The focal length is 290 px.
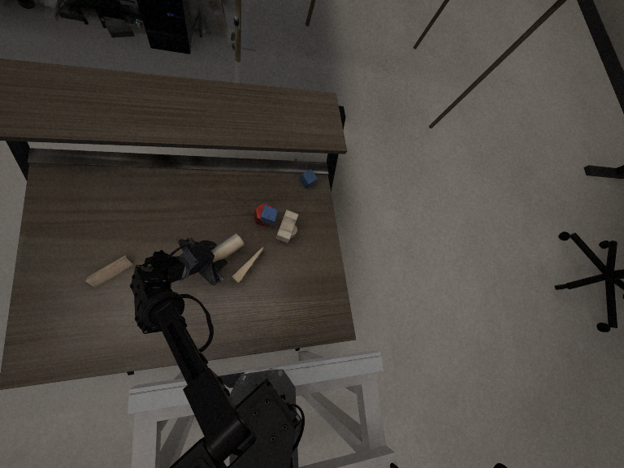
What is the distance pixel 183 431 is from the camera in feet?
2.814

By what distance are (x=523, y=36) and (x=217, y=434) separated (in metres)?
1.793

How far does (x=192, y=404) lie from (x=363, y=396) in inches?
20.46

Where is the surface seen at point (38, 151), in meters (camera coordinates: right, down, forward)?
(-0.549, -0.166, 0.577)

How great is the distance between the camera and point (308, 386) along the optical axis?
25.18 inches

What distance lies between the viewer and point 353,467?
1.909 ft

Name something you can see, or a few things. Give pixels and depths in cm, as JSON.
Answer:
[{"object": "wooden triangular wedge", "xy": [104, 275], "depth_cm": 54.1}, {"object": "wooden arch", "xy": [289, 227], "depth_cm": 63.1}]

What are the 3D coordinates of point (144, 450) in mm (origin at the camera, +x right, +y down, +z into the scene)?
(-312, 402, 534)

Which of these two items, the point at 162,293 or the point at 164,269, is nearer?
the point at 162,293

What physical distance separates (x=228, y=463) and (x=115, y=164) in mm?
633

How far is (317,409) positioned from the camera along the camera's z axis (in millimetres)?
1024

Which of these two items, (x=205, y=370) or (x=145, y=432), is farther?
(x=145, y=432)

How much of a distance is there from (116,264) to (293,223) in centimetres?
35.1

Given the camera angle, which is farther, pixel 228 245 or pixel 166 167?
pixel 166 167

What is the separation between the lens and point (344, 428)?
0.777 metres

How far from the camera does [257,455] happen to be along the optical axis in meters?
0.228

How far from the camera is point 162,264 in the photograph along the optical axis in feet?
1.381

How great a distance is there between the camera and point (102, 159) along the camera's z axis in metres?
0.605
